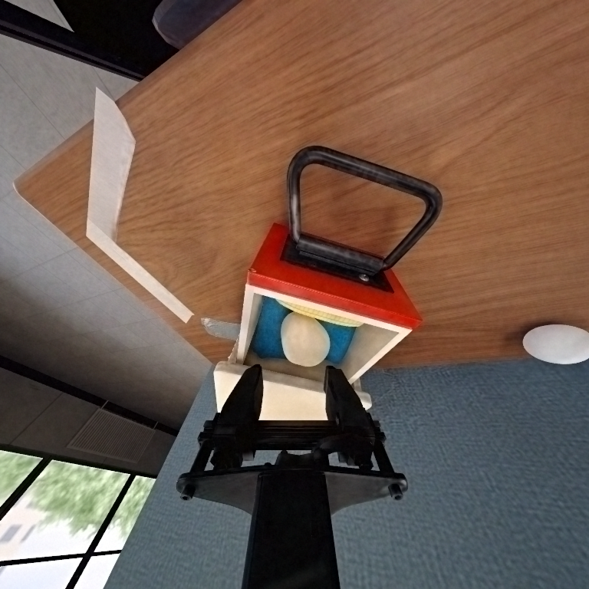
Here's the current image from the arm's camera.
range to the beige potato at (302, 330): 5.7 inches
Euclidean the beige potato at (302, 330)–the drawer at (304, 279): 2.0 inches
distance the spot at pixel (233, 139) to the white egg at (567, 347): 14.6 inches
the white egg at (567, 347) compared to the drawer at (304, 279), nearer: the drawer
